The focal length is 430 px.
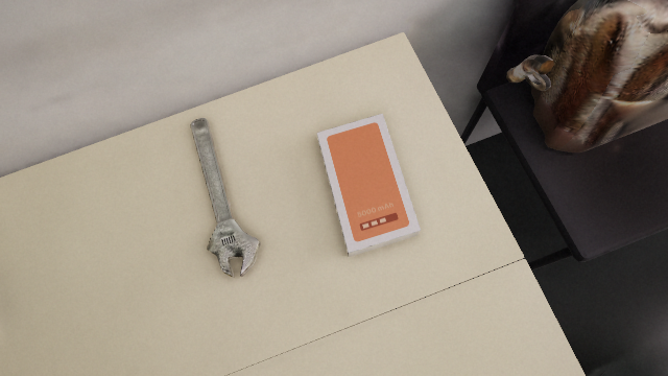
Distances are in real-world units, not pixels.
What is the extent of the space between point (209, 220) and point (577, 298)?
114.1 centimetres

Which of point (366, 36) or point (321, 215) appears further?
point (366, 36)

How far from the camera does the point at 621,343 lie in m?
1.213

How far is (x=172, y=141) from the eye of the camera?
655 millimetres

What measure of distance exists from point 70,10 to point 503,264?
0.602m

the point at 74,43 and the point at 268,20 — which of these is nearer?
the point at 74,43

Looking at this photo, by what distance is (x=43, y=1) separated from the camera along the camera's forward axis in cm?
44.0

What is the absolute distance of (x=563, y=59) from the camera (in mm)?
749

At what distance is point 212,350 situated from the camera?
1.816 feet

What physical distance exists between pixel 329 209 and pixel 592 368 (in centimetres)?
105.1

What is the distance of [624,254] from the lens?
1.293 metres

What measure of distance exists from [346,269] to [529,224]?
0.963 metres

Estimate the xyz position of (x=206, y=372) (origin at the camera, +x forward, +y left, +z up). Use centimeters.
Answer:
(54.5, 16.4, -23.6)

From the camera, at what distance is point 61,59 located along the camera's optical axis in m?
0.511

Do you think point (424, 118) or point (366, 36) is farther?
point (366, 36)

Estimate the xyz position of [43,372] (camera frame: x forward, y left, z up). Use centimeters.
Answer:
(55.4, 37.8, -23.9)

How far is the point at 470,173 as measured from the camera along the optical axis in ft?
2.024
